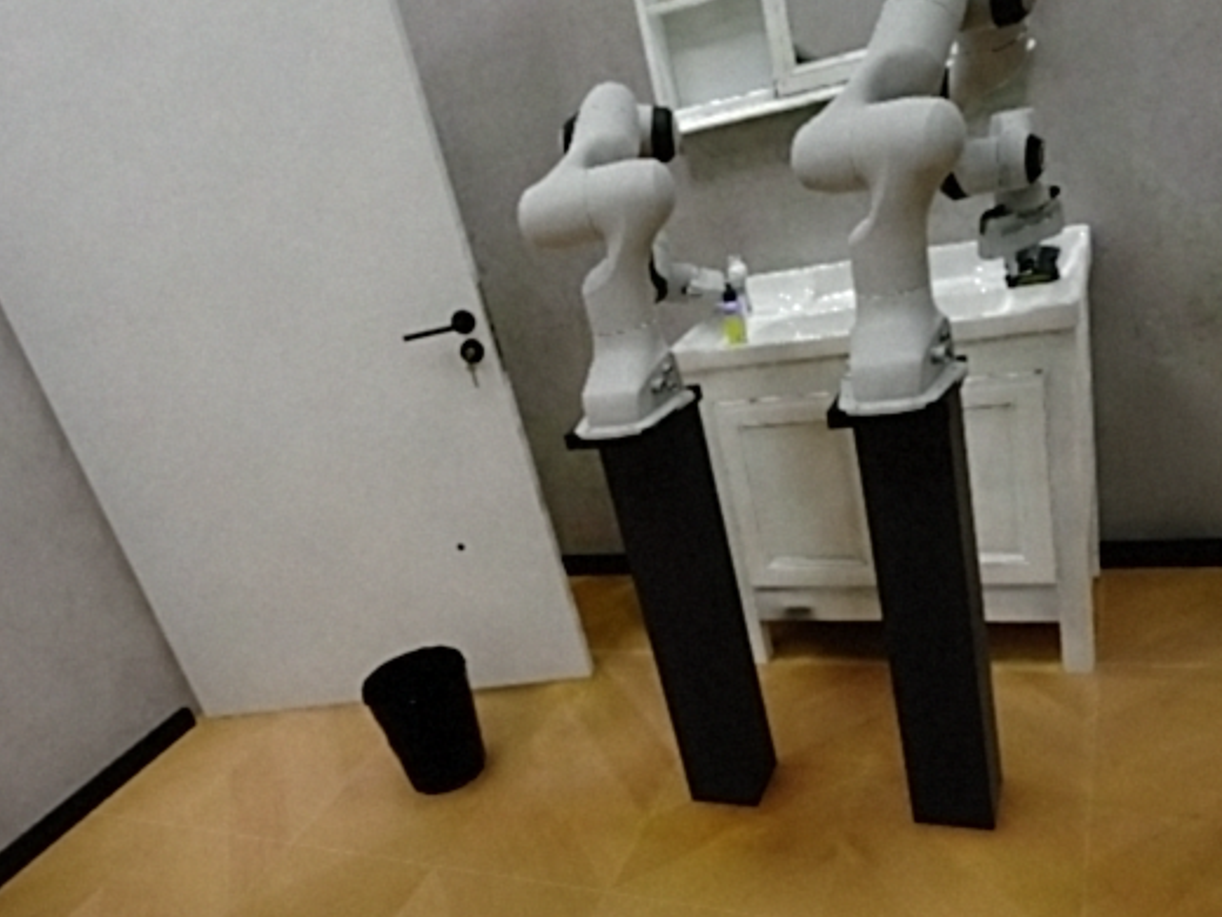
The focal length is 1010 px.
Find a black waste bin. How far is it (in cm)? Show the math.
Location: (412, 725)
Opposite edges: (400, 654), (466, 784)
Size in pixels = √((466 − 400)² + (784 − 654)²) = 146 px
Actual size ≈ 33.9 cm
Depth = focal length × actual size ÷ size in pixels = 1010 × 33.9 ÷ 146 = 234.5 cm
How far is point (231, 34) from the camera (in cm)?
202.6
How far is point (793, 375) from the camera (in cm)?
207.2
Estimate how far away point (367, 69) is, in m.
2.01
